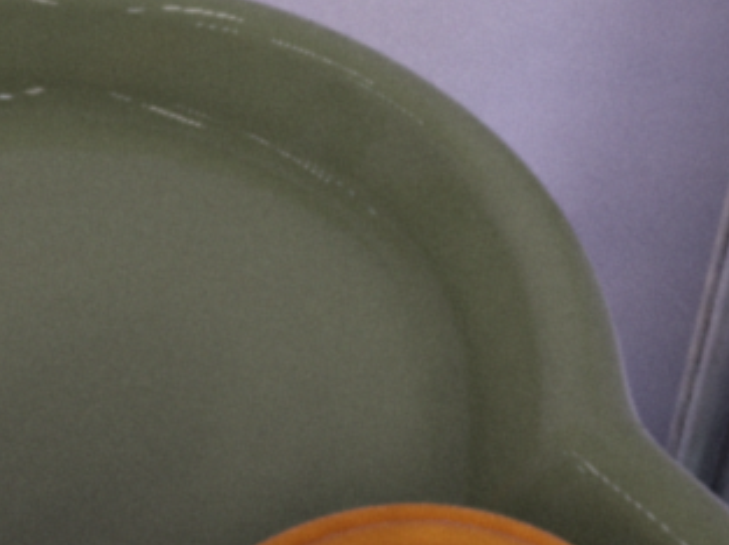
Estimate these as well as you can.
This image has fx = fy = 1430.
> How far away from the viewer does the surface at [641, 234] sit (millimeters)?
Maybe 450mm.
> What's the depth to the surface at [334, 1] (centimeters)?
I'd estimate 41.0cm.
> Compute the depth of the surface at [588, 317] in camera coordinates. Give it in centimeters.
The camera is 14.3cm from the surface at [588, 317].
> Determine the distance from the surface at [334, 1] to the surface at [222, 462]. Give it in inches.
Around 11.2in, point to point.
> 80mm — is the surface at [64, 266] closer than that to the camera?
no
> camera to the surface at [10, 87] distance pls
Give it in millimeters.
The surface at [10, 87] sits about 180mm away.
